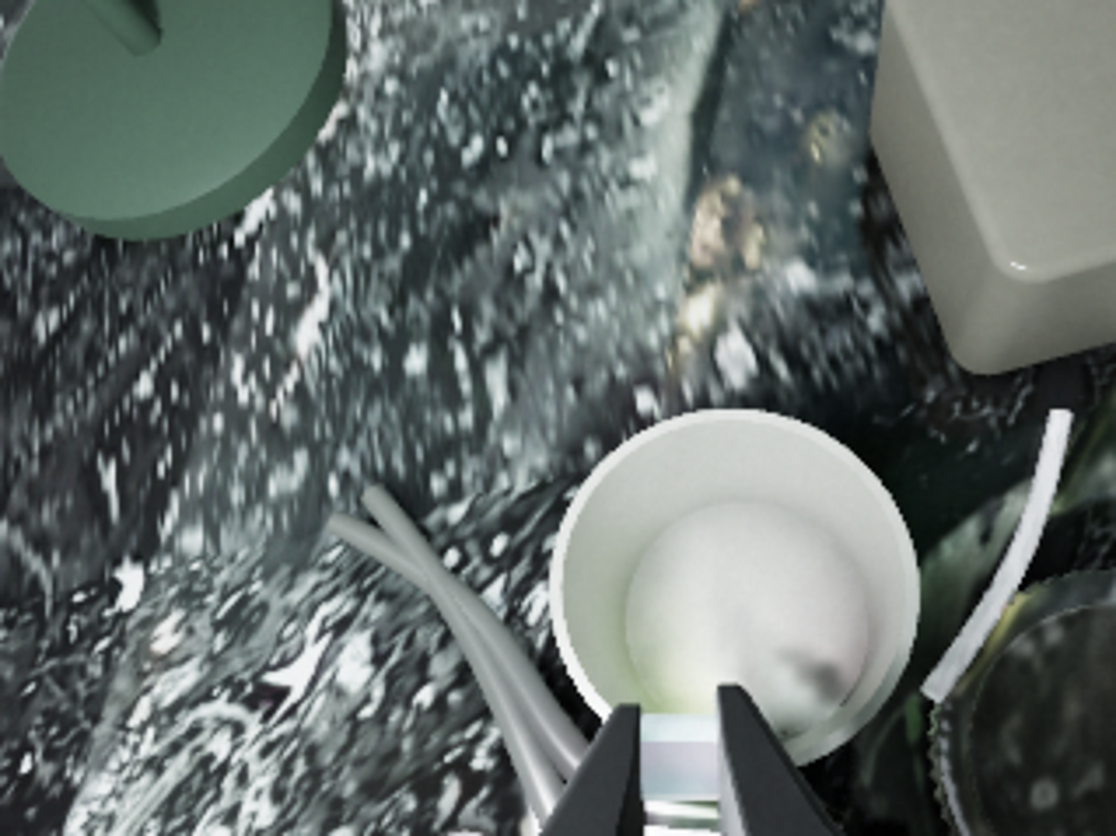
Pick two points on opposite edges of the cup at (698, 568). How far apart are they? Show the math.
Physical size ≈ 6.0 cm
Opposite edges: (556, 535), (916, 620)
Size in the image = √((916 − 556)² + (620 − 535)²) = 370 px
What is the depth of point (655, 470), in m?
0.182
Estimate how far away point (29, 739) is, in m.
0.236
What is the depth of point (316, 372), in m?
0.251
